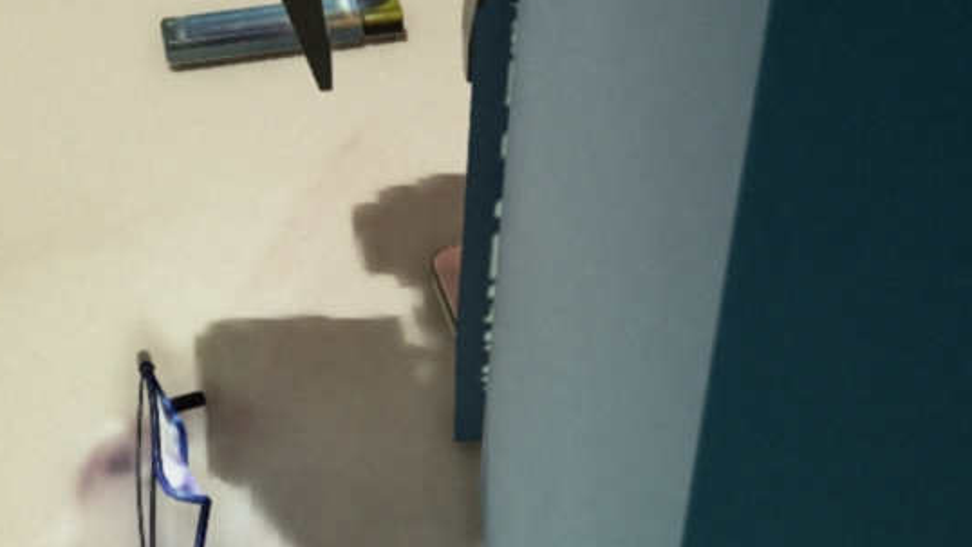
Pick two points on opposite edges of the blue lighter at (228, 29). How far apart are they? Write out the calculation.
Real size ≈ 1.7 cm
Edge pixels: (226, 11), (232, 55)
Size in the image = √((232 - 226)² + (55 - 11)²) = 44 px
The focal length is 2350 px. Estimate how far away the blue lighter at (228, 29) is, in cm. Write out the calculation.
Distance from the camera = focal length × real size / size in the image = 2350 × 1.7 / 44 = 90.8 cm
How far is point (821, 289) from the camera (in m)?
0.369
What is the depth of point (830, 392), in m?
0.384
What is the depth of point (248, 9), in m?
0.878
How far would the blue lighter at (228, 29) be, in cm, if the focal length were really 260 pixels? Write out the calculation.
Distance from the camera = focal length × real size / size in the image = 260 × 1.7 / 44 = 10.0 cm
